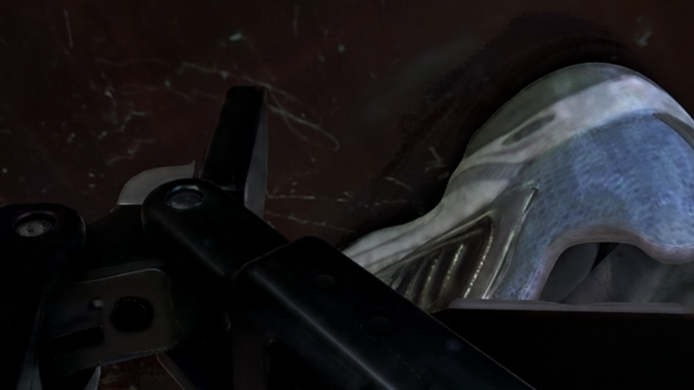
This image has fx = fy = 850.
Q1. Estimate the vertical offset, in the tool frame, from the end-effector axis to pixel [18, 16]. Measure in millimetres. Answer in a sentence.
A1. Shift 32 mm down.

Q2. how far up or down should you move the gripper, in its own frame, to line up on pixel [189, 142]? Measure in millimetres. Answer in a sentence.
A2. It's 91 mm down.

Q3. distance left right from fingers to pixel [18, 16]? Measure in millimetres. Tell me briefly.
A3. About 156 mm to the left, I think.

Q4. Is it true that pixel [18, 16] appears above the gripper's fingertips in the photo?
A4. Yes.

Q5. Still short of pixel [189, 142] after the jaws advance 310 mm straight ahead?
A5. no

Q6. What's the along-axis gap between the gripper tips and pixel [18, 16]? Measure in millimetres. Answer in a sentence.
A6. It's 161 mm.

